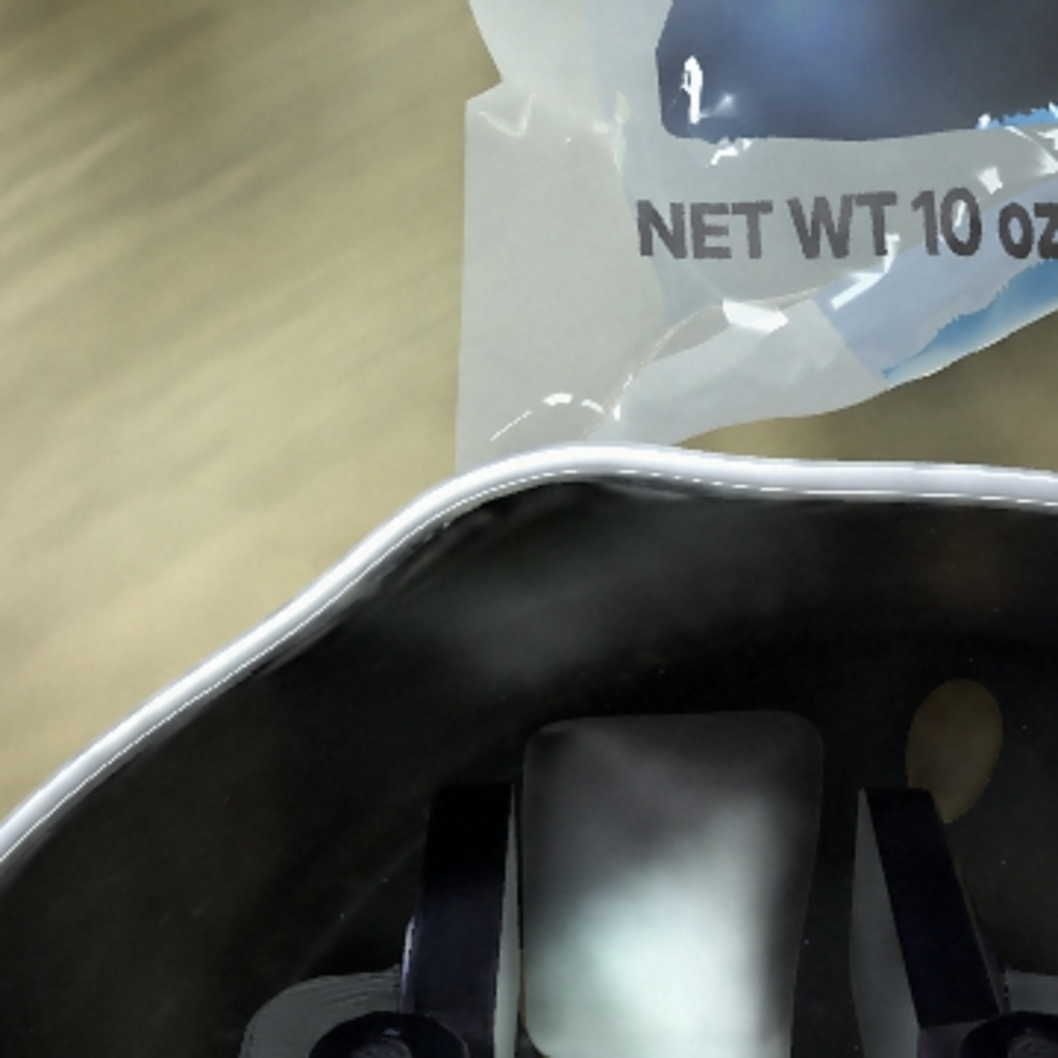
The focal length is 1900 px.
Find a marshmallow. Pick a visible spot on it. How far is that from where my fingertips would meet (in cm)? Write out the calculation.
Where the fingertips would meet: at (684, 870), depth ≈ 17.8 cm
Marshmallow: at (709, 889), depth ≈ 16.4 cm
Forward = object depth - fingertip depth = 16.4 - 17.8 = -1.4 cm
Right of the fingertips ≈ 0.2 cm
Down from the fingertips ≈ -0.1 cm
Distance = √(forward² + right² + down²) = √((-1.4)² + 0.2² + (-0.1)²) = 1.4 cm
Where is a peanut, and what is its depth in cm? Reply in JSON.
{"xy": [944, 733], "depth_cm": 18.6}
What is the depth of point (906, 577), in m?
0.158
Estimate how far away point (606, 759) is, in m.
0.168
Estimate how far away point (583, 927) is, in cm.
16.6
